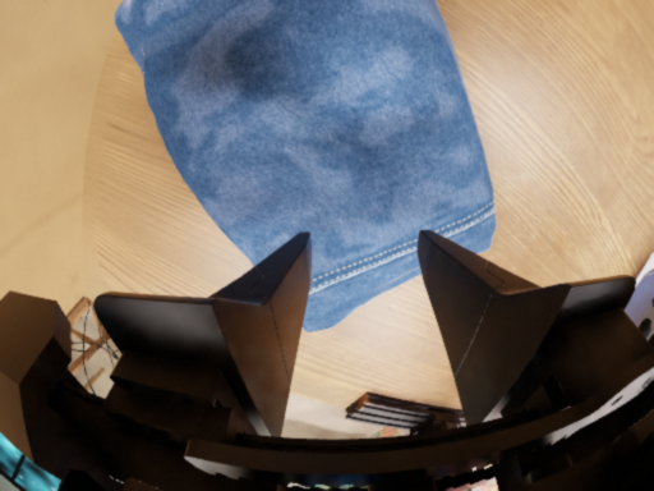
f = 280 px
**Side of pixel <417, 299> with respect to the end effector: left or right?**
Right.

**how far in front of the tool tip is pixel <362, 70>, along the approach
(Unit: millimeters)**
57 mm.

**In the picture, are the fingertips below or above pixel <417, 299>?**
Above.

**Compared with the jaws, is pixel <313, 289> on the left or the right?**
Left.

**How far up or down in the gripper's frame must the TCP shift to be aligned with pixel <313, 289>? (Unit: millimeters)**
Down 66 mm.

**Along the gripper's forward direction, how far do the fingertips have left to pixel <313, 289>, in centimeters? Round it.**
5 cm.

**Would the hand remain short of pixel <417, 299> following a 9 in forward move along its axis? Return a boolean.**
False

